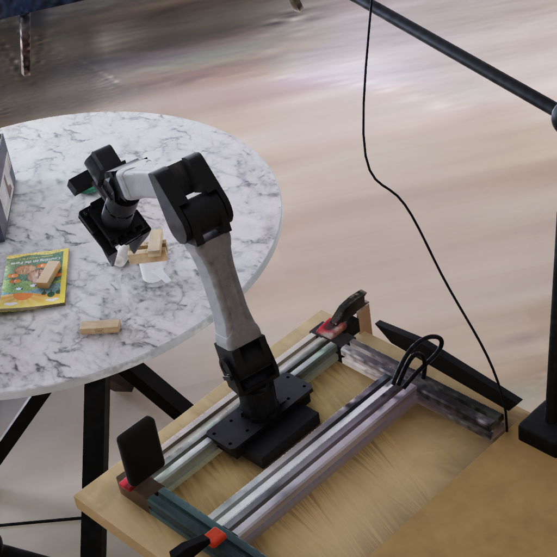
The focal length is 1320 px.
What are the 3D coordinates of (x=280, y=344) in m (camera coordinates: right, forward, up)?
(0.004, 2.472, -0.124)

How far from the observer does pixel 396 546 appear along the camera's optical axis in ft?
6.669

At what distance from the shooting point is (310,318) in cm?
252.4

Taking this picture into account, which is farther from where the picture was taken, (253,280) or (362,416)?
(253,280)

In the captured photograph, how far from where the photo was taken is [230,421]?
7.393 feet

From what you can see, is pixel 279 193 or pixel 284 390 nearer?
pixel 284 390

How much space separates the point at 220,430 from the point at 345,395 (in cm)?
24.5

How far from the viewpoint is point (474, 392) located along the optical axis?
229.6 centimetres

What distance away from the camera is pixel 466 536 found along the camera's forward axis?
2032 mm

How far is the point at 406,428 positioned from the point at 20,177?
1.235 m

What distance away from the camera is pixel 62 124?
3.215 m

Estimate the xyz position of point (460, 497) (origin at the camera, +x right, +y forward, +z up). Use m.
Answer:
(0.289, 2.098, -0.349)

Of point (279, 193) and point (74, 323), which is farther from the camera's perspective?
point (279, 193)

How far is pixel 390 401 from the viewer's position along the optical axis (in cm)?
224.5

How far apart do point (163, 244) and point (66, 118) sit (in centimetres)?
76.5

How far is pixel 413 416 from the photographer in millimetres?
2267

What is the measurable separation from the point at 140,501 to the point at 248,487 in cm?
18.1

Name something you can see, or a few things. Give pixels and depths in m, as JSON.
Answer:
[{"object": "wooden block", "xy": [87, 326], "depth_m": 2.518}, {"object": "white scoop", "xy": [157, 269], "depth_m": 2.609}]
